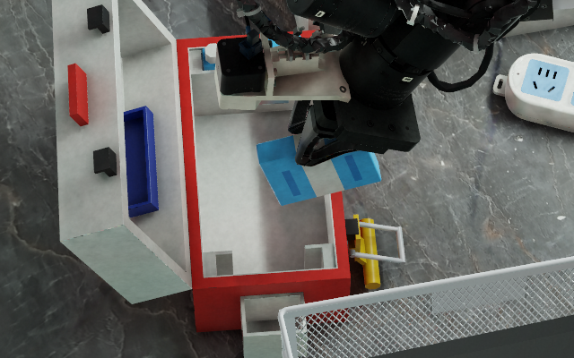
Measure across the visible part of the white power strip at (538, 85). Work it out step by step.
Physical span ≈ 5.7 cm
Edge pixels: (530, 121), (546, 55)
Apparent span = √((546 - 530)² + (121 - 55)²) = 68 px
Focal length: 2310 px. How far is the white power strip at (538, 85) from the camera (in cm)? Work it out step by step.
Depth = focal length × physical span / apparent span = 2310 × 5.7 / 68 = 193.6 cm
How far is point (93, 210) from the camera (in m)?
1.676
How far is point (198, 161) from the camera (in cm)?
189.4
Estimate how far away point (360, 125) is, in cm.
160.5
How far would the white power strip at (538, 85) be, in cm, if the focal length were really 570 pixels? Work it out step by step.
Depth = focal length × physical span / apparent span = 570 × 5.7 / 68 = 47.8 cm
